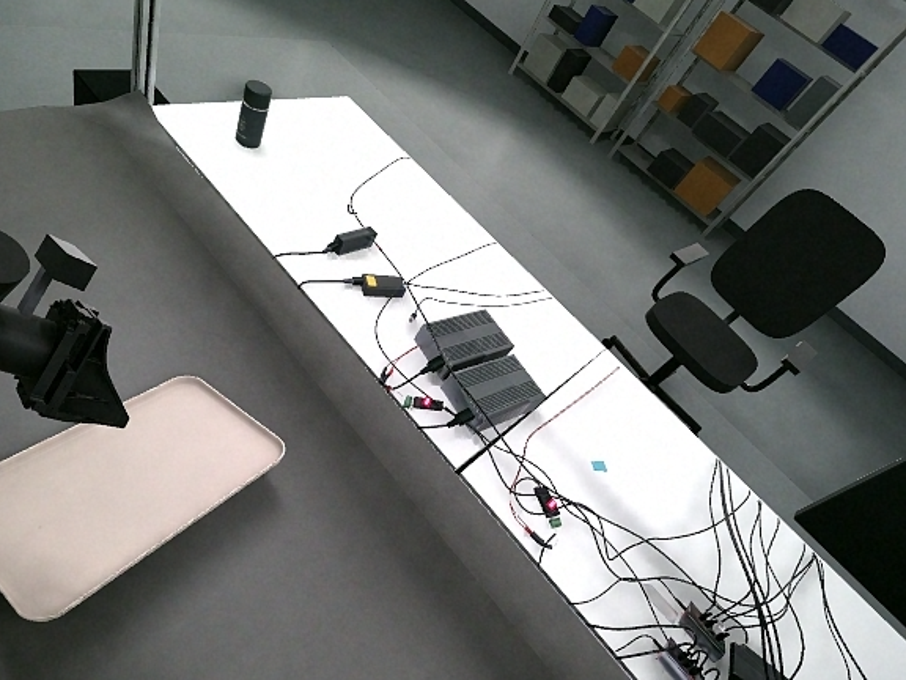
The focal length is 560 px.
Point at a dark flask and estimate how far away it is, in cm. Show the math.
Location: (252, 118)
Opposite edges: (247, 147), (260, 81)
Span in pixels = sqrt((260 - 247)^2 + (147 - 81)^2) = 67 px
Physical span ≈ 16.9 cm
Depth = focal length * physical span / span in pixels = 560 * 16.9 / 67 = 141.3 cm
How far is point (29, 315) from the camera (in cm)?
50.7
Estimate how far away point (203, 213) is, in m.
1.271
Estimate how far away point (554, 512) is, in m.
1.139
